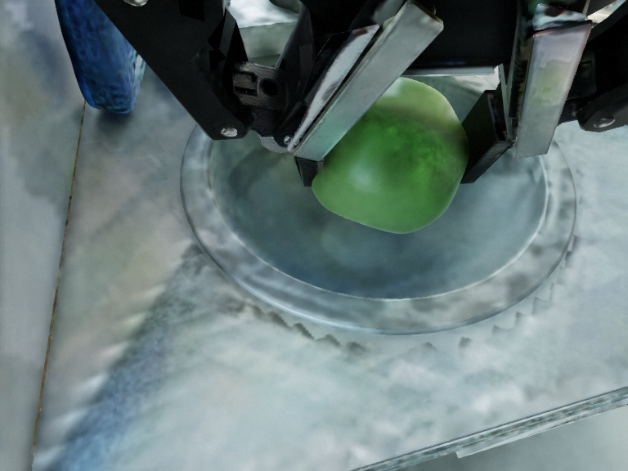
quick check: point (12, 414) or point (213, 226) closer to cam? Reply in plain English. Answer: In the depth comparison of point (12, 414) and point (213, 226), the closer one is point (12, 414).
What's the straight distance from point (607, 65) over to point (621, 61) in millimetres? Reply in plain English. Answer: The vector from point (607, 65) to point (621, 61) has a length of 7 mm.
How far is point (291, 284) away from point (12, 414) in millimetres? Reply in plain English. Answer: Straight-line distance, point (291, 284) to point (12, 414): 81 mm.
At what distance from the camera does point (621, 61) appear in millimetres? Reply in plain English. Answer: From the viewpoint of this photo, point (621, 61) is 115 mm away.
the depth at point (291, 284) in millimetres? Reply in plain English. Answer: The camera is separated from point (291, 284) by 129 mm.
